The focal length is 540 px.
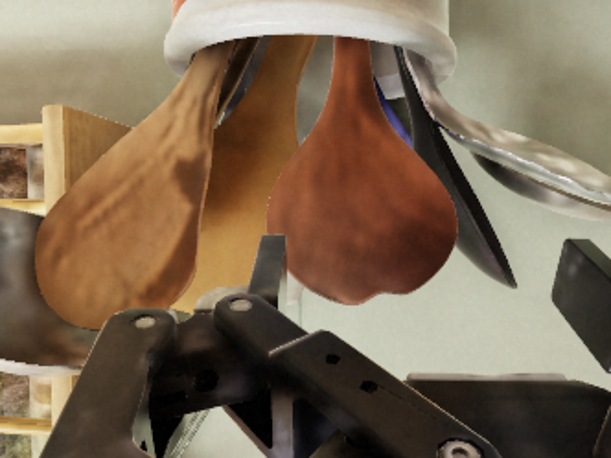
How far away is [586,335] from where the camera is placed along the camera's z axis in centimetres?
13.9

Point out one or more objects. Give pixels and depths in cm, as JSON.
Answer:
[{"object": "wide wooden spoon", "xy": [138, 186], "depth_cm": 22.5}, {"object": "dark wooden spoon", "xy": [332, 201], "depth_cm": 18.5}]

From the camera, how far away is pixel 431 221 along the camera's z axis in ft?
0.610

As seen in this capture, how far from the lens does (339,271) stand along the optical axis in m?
0.177

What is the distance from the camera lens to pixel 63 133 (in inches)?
11.71

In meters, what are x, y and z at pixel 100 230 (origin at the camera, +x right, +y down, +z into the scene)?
(-0.081, 0.002, 0.221)

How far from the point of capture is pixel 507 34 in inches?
13.03

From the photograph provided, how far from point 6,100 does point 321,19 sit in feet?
0.995

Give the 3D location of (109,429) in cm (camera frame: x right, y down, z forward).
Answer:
(-2.9, 3.0, 8.0)

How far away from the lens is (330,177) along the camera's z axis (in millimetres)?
189

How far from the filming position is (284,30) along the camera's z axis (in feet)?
0.712

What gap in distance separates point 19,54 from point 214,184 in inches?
9.64

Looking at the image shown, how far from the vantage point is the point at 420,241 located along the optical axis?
182mm
